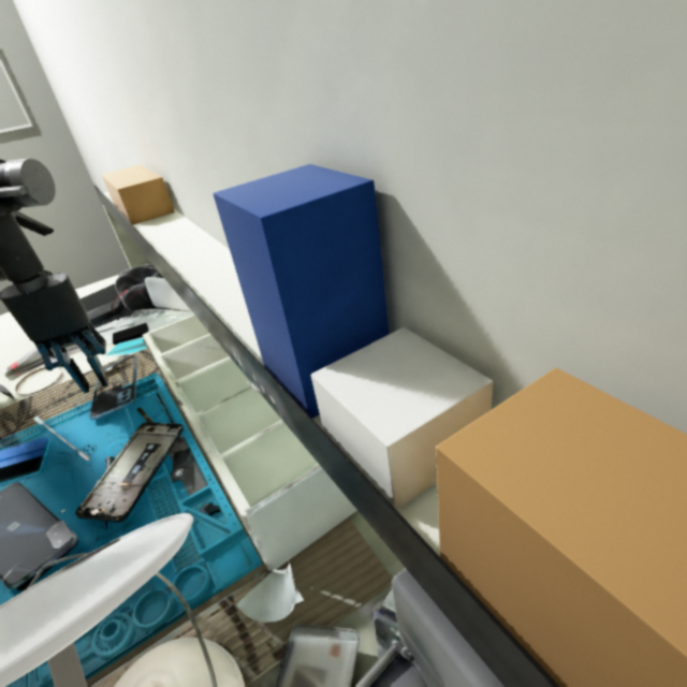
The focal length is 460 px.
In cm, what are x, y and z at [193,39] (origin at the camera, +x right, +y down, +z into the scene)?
(-16.1, -32.7, 49.2)

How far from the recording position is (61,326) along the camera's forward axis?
69.7 centimetres

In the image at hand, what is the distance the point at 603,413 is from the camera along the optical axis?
0.21 m

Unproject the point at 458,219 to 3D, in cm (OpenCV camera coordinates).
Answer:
(6.8, -7.3, 26.9)

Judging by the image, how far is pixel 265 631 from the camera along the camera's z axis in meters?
0.44

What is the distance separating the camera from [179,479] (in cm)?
59.5

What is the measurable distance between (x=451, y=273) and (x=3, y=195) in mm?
549

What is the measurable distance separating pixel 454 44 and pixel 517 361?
0.17 m

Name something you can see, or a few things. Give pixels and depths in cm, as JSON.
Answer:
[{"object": "black phone component", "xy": [176, 472], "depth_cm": 60.8}, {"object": "dark grey phone midframe", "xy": [118, 394], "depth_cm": 76.1}, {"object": "white desk lamp", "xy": [89, 584], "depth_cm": 25.7}, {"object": "tan cardboard box", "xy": [148, 203], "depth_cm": 89.2}]

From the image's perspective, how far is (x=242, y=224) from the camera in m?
0.32

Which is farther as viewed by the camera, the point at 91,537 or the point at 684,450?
the point at 91,537

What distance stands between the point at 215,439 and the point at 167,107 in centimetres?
49.3

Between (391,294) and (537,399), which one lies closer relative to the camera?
(537,399)

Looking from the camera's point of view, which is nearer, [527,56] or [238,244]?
[527,56]

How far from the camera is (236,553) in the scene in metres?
0.51

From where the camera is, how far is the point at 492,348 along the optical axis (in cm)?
29.1

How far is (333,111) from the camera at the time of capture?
33.0 centimetres

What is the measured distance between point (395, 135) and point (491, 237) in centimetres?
9.2
